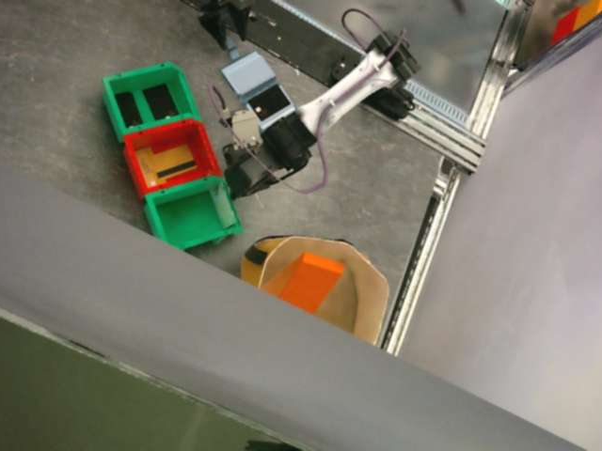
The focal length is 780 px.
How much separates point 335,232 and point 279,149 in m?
0.403

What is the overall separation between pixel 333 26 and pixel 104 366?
1126 mm

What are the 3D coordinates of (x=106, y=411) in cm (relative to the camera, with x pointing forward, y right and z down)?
(215.7, -53.7, 51.4)

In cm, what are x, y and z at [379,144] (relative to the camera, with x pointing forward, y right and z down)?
(177.3, 17.8, -18.5)

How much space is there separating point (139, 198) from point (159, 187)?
7.8 centimetres

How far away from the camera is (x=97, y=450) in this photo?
2.125 meters

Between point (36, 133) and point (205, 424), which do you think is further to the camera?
point (205, 424)

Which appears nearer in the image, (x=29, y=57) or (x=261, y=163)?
(x=261, y=163)

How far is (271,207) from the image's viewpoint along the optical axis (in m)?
1.641

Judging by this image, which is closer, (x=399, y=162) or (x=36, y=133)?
(x=36, y=133)

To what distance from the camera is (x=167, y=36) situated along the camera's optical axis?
1.647 meters

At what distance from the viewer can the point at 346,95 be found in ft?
4.291

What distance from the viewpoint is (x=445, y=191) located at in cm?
185.4

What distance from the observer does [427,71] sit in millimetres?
1863

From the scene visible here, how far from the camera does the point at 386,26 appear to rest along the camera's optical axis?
6.068 ft

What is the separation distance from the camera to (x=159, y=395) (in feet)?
7.277

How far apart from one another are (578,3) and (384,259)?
96.1 centimetres
